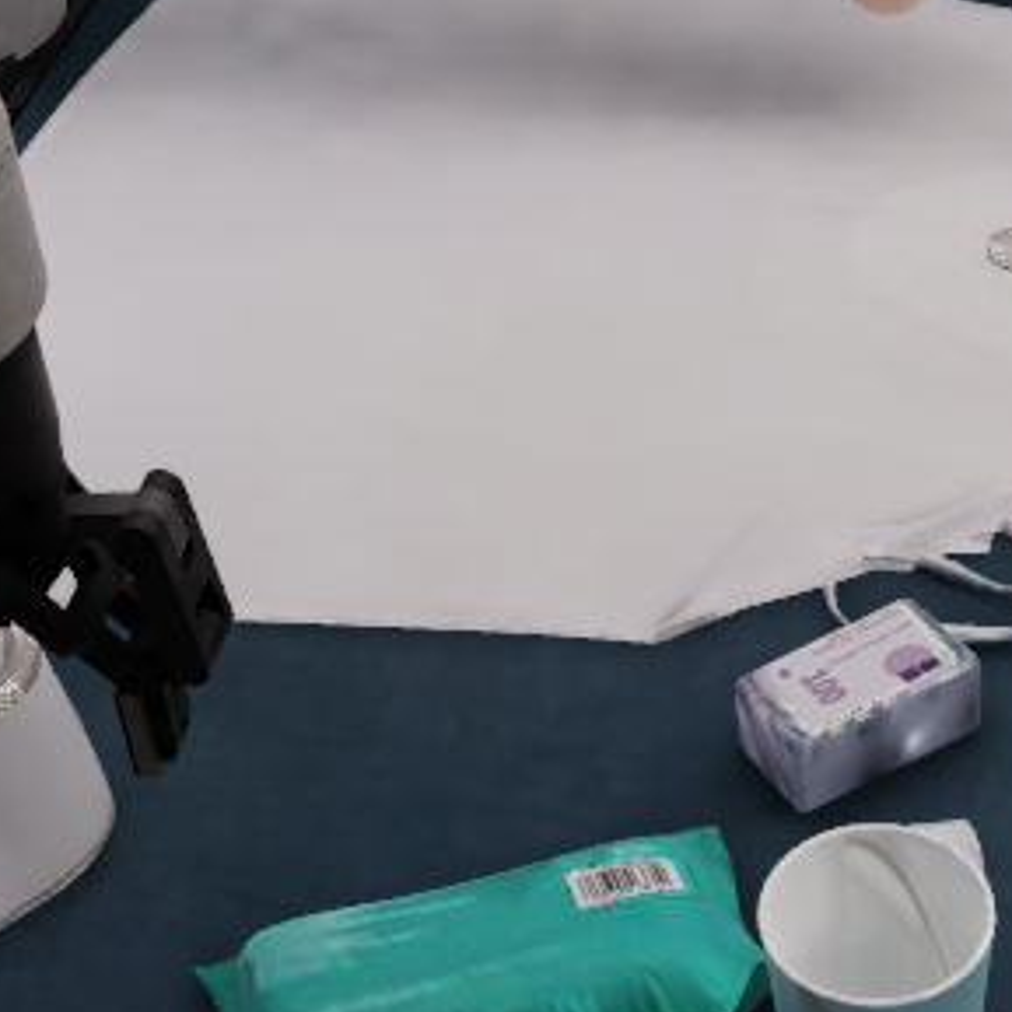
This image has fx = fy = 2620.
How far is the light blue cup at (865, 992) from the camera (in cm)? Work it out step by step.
True size: about 6.8 cm
Endpoints: (774, 996), (983, 989)
Size in pixels = sqrt((983 - 774)^2 + (996 - 989)^2) = 209 px
Distance from the camera = focal length * true size / size in pixels = 2620 * 6.8 / 209 = 85.2 cm
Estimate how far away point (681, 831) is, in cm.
101.7
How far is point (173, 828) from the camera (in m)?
1.063
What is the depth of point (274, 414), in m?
1.247
